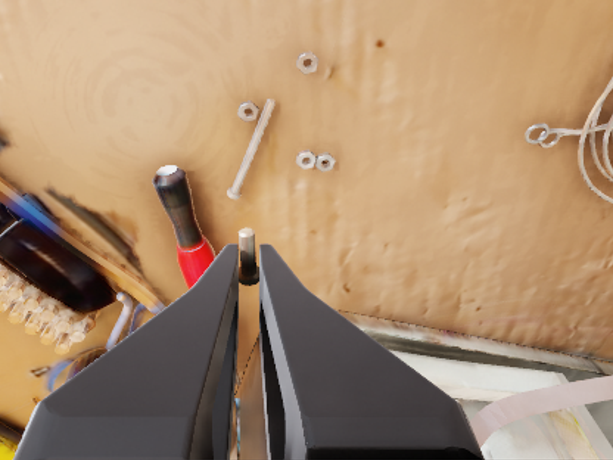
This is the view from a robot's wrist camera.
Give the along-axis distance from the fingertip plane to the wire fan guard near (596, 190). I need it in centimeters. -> 6.4 cm or so.
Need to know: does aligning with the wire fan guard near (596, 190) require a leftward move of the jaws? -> no
